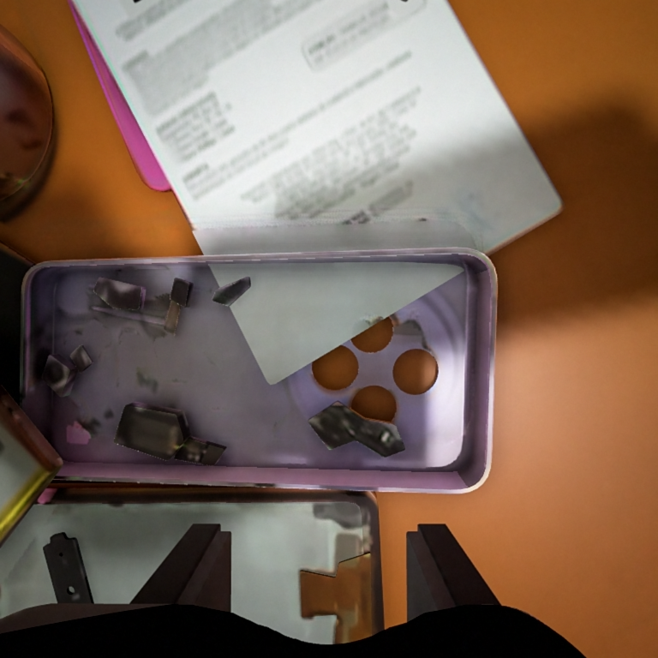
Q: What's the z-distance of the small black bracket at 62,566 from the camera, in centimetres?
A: 12.7cm from the camera.
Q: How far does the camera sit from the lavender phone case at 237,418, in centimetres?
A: Maybe 12.4cm.
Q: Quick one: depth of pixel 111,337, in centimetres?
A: It's 12.8cm away.
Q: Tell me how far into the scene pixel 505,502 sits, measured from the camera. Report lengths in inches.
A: 4.7in, roughly.
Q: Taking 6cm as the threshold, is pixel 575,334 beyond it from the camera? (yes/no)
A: yes
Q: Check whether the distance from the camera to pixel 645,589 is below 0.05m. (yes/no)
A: no
